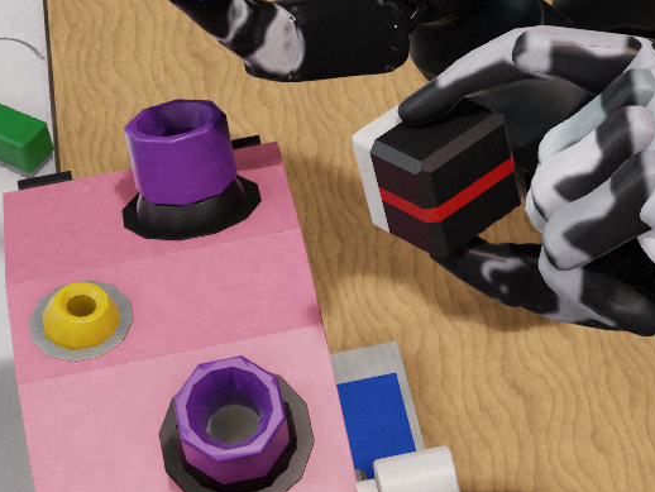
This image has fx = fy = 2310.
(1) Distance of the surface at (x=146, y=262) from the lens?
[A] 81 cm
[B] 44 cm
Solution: [A] 81 cm
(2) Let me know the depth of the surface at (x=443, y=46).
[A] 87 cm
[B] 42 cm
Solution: [A] 87 cm
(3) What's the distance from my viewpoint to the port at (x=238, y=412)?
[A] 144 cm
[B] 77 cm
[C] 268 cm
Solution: [B] 77 cm
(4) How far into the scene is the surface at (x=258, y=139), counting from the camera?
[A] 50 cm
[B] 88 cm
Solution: [B] 88 cm
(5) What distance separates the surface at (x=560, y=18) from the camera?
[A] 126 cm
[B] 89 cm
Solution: [B] 89 cm
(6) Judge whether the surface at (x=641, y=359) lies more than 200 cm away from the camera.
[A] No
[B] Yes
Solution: [A] No
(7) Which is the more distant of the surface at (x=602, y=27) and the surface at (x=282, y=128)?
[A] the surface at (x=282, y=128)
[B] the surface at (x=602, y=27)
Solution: [A] the surface at (x=282, y=128)
